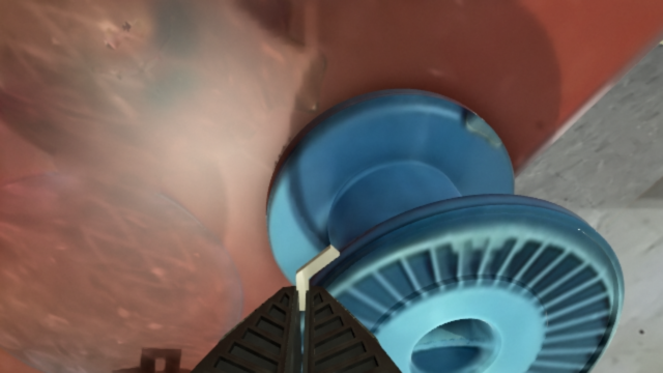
camera to pixel (31, 310) distance pls
Give it in meters. Format: JSON Answer: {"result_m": 0.255}
Between the bent white strip at (301, 283) and pixel (573, 322), what's closest to the camera? Format: JSON Answer: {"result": "bent white strip at (301, 283)"}
In three-dimensional space, how far apart are pixel (573, 322) and the bent white strip at (301, 283) in meters? Format: JSON Answer: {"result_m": 0.118}
What's the depth to pixel (23, 156) in meters? Format: JSON Answer: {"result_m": 0.211}
What's farther from the viewpoint: pixel (411, 170) or pixel (144, 17)? Format: JSON Answer: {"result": "pixel (411, 170)"}
What's the z-distance of pixel (115, 79) from the camera in meters? Format: JSON Answer: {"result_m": 0.200}
